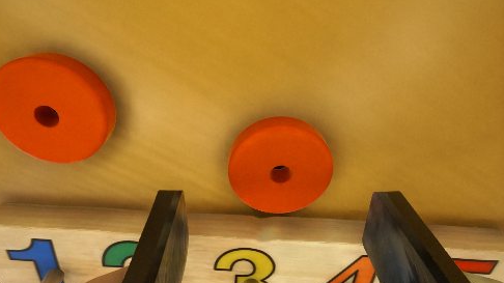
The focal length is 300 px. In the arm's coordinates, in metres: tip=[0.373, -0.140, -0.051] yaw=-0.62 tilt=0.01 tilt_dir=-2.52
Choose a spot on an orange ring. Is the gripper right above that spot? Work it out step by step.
Orange ring: pixel (312, 175)
Where the gripper would land: (269, 163)
Error right in the image ≈ 0.014 m
Error up in the image ≈ 0.003 m
Image right, in the arm's axes = (cos(yaw), sin(yaw)) = (cos(-0.62), sin(-0.62)) = (0.814, -0.581)
Image up, in the arm's axes = (-sin(yaw), cos(yaw)) = (0.581, 0.814)
Move = error right × image right + error up × image up = 0.014 × (0.814, -0.581) + 0.003 × (0.581, 0.814) = (0.013, -0.006) m
Goal = tip + move = (0.373, -0.140) + (0.013, -0.006) = (0.386, -0.146) m
Distance to move = √(0.013² + (-0.006)²) = 0.014 m
Lined up (within 0.02 m)? 0.014 < 0.02, so yes
